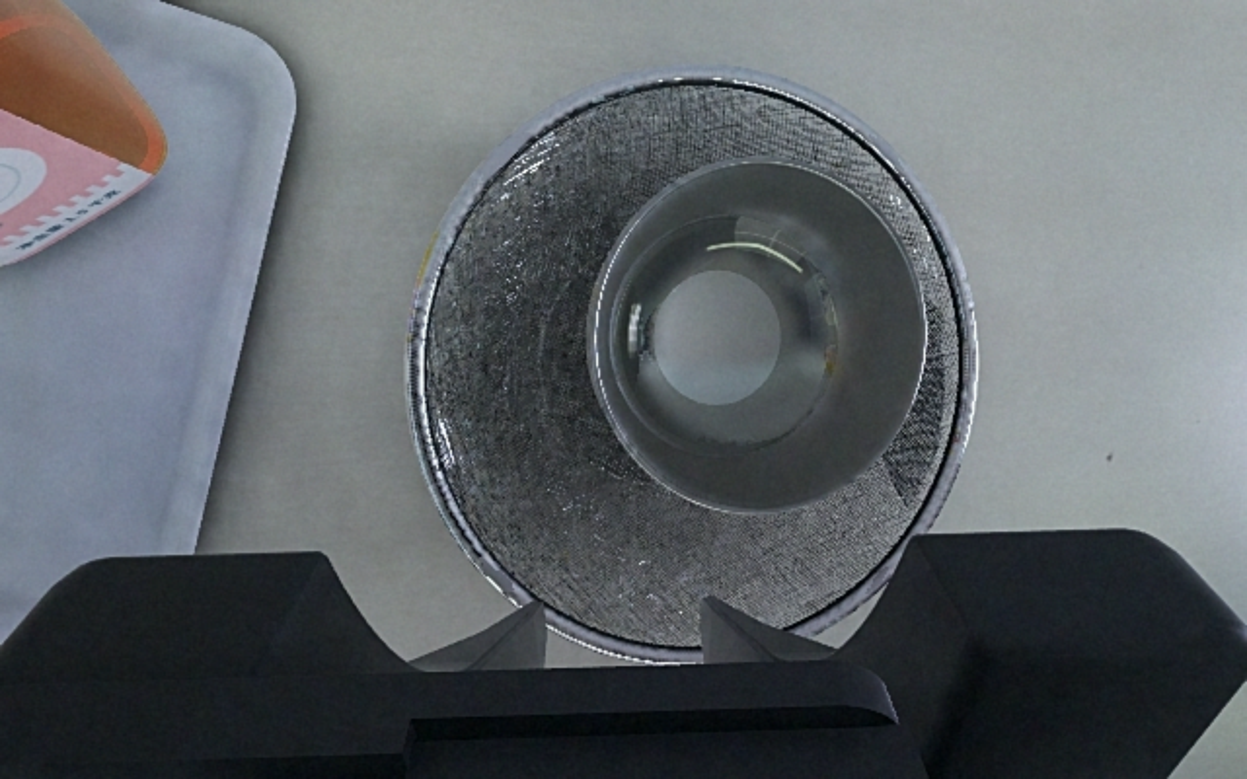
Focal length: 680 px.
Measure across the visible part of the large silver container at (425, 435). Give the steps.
Physical span: about 21.9 cm
Edge pixels: (409, 426), (971, 296)
Apparent span = sqrt((971 - 409)^2 + (426 - 296)^2) = 577 px
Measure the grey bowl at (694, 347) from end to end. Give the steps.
Physical span: about 13.5 cm
Edge pixels: (633, 459), (882, 210)
Apparent span = sqrt((882 - 633)^2 + (459 - 210)^2) = 352 px
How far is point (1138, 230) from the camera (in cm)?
38.1
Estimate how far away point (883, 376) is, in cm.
28.6
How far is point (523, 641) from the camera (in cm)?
12.8
